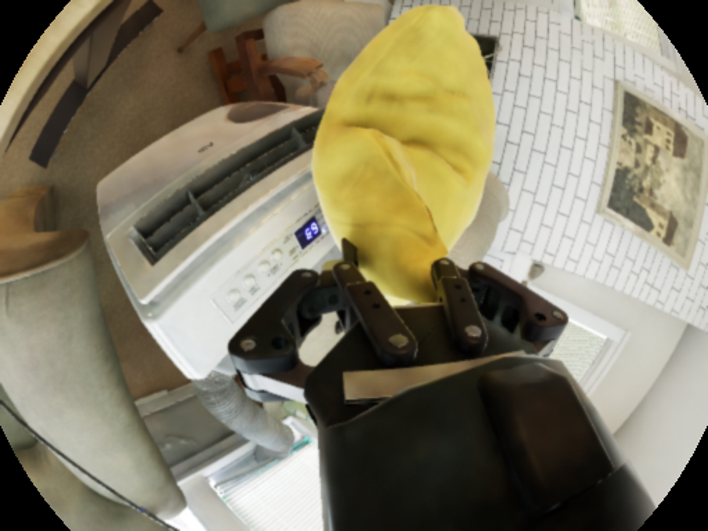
**Question:** Would you say the yellow pillow near x=419, y=132 lies more than 14 cm from where the camera is? (yes/no)
**Answer:** yes

**Question:** Camera distance of the surface at x=329, y=33? Use a full sentence.
**Answer:** From where the picture was taken, the surface at x=329, y=33 is about 59.8 cm away.

**Question:** How far from the camera would you say the surface at x=286, y=353 is? Use a full sentence.
**Answer:** From the viewpoint of this photo, the surface at x=286, y=353 is 7.8 cm away.

**Question:** please estimate depth for the exhaust hose near x=227, y=411
Use a full sentence.
**Answer:** The exhaust hose near x=227, y=411 appears at a camera distance of 64.1 cm.

**Question:** Give me the range from the camera to the surface at x=506, y=224. Use a full sentence.
**Answer:** From the viewpoint of this photo, the surface at x=506, y=224 is 119.9 cm away.

**Question:** I need to know which is nearer the camera, the surface at x=101, y=375 or the surface at x=610, y=165. Use a full sentence.
**Answer:** For the surface at x=101, y=375 versus the surface at x=610, y=165, closer to the camera is the surface at x=101, y=375.

**Question:** Tell me which of the surface at x=581, y=199 and the surface at x=414, y=78 is more distant from the lens. Use a full sentence.
**Answer:** Of the surface at x=581, y=199 and the surface at x=414, y=78, the one sitting further away is the surface at x=581, y=199.

